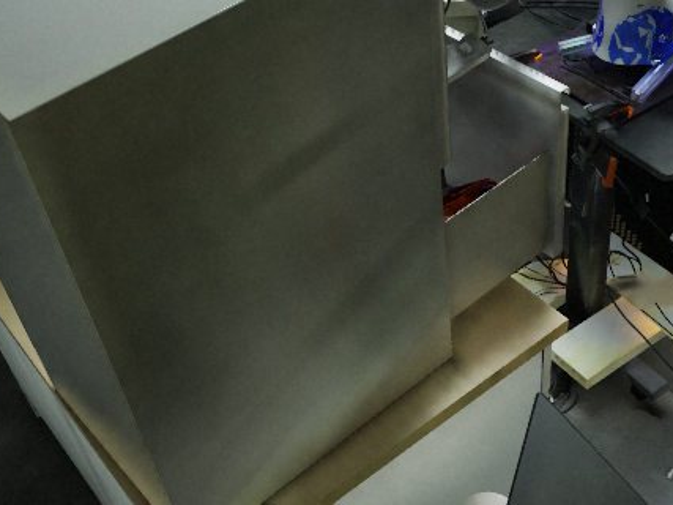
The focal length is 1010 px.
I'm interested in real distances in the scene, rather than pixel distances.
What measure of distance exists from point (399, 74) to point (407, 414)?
52.1 centimetres

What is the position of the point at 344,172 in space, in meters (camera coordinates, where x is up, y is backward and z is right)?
(0.087, -1.103, 0.009)

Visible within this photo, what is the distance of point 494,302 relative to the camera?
1.525 m

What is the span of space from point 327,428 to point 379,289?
0.697ft

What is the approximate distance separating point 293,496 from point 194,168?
21.58 inches

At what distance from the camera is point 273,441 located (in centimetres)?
126.9

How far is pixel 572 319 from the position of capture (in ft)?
8.321

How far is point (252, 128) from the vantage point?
0.982m

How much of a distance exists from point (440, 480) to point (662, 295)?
3.868 ft

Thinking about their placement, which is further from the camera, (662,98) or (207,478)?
(662,98)

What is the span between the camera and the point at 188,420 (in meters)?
1.139

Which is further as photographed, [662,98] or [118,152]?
[662,98]

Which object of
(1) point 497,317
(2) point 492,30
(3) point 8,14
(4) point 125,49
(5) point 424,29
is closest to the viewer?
(4) point 125,49

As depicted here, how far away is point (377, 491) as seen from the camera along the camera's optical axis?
4.675ft

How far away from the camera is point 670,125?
1.951m

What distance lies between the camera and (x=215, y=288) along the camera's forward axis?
106.0 centimetres

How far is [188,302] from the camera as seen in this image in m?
1.044

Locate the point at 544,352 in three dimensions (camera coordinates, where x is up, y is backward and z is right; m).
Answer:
(-0.150, -1.516, 0.313)

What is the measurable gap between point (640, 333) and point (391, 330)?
1272 millimetres

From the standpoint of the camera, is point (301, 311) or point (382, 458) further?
point (382, 458)

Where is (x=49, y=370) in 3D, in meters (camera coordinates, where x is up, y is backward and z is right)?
(-0.166, -1.439, -0.406)

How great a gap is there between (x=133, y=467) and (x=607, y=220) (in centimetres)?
136.7

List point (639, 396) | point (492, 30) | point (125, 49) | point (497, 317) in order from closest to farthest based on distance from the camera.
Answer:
1. point (125, 49)
2. point (497, 317)
3. point (492, 30)
4. point (639, 396)
